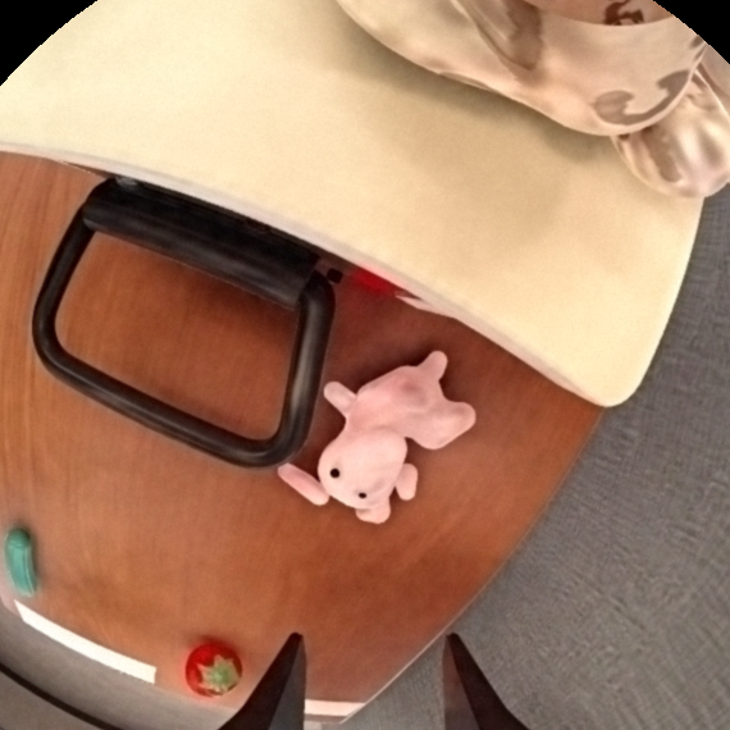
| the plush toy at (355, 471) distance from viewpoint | 0.111 m |
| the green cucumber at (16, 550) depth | 0.114 m |
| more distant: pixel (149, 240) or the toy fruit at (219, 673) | the toy fruit at (219, 673) |
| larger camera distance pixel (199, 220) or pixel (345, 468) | pixel (345, 468) |
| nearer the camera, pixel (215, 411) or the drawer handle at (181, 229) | the drawer handle at (181, 229) |
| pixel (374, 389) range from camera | 0.122 m |
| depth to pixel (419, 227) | 0.030 m |
